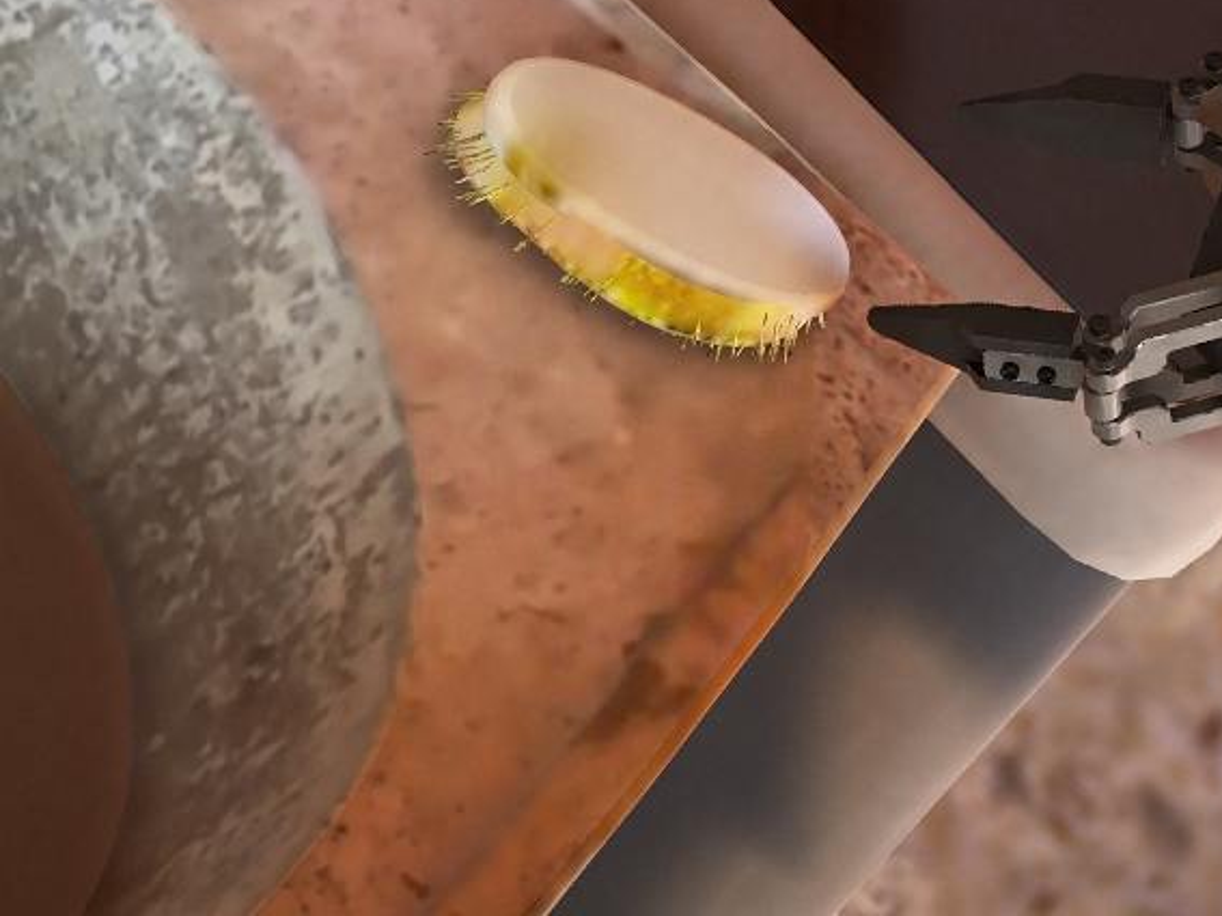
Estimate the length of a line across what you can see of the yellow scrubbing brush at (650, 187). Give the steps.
True span ≈ 6.1 cm
Endpoints: (588, 292), (696, 112)
Span in pixels = √((696 − 588)² + (292 − 112)²) = 210 px
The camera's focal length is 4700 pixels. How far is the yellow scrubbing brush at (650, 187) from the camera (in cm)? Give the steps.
Depth = focal length × true span / span in pixels = 4700 × 6.1 / 210 = 136.5 cm
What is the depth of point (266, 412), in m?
1.306
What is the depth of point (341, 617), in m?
1.257
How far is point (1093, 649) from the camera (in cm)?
264.0
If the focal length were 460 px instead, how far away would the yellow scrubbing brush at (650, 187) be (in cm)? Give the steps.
Depth = focal length × true span / span in pixels = 460 × 6.1 / 210 = 13.4 cm
